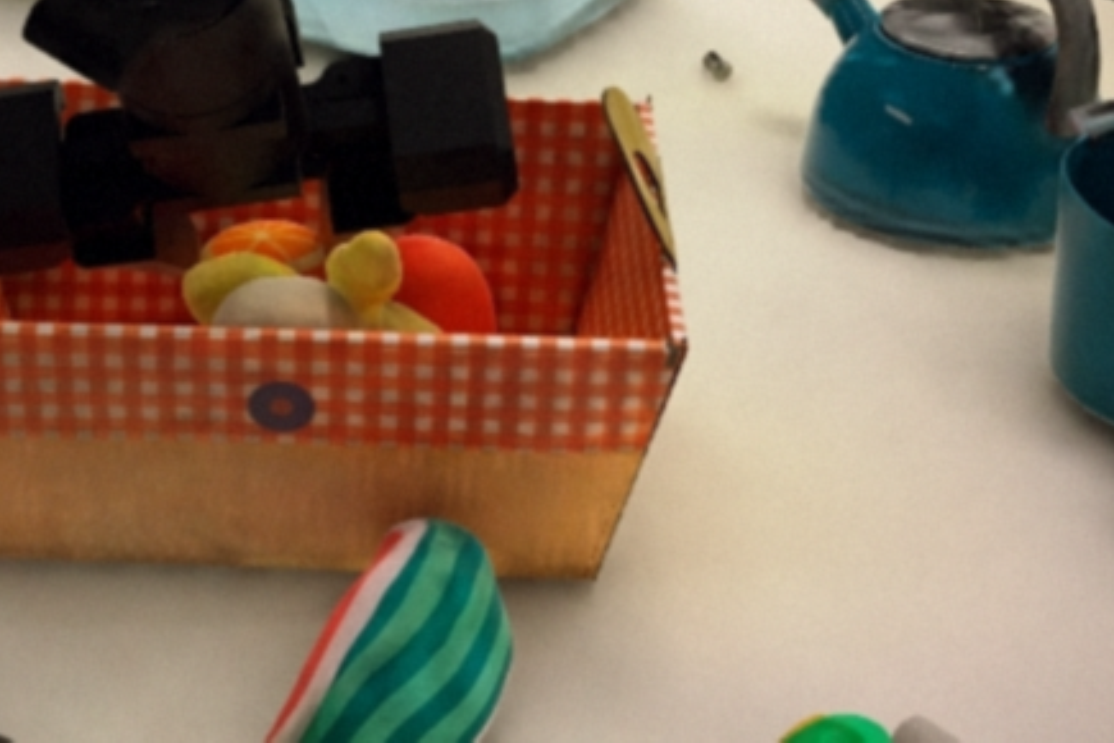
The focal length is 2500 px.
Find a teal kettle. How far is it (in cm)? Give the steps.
Position in the image: (987, 149)
Edges: (837, 58), (1100, 66)
Size in the image = √((1100 − 837)² + (66 − 58)²) = 263 px
True size ≈ 10.7 cm
Distance = focal length × true size ÷ size in the image = 2500 × 10.7 ÷ 263 = 101.7 cm
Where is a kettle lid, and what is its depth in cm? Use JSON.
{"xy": [1000, 29], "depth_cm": 101.0}
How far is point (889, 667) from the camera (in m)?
0.76
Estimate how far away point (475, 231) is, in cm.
91.7
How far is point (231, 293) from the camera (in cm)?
78.8
